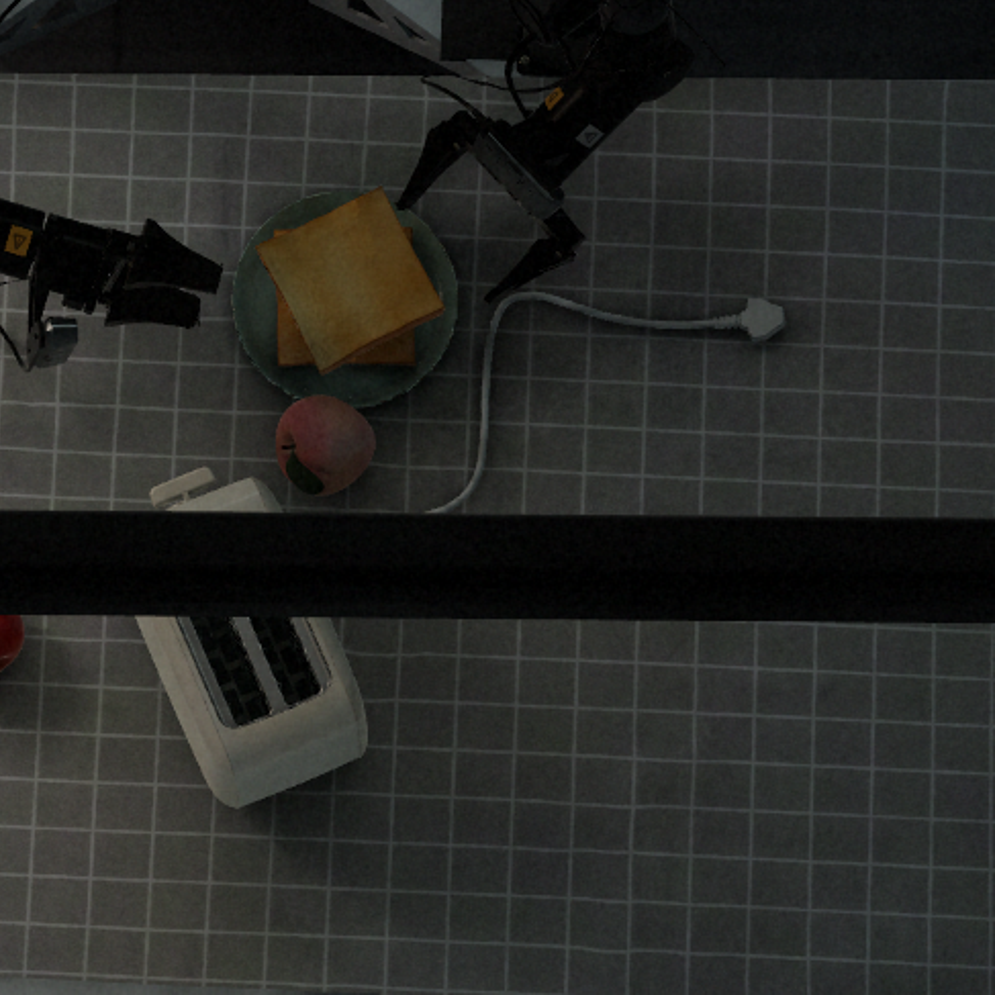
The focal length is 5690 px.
(1) Tell me how wide the pink peach located at (332, 436) is.
[1] 0.15 m [2] 0.08 m [3] 0.29 m
Solution: [2] 0.08 m
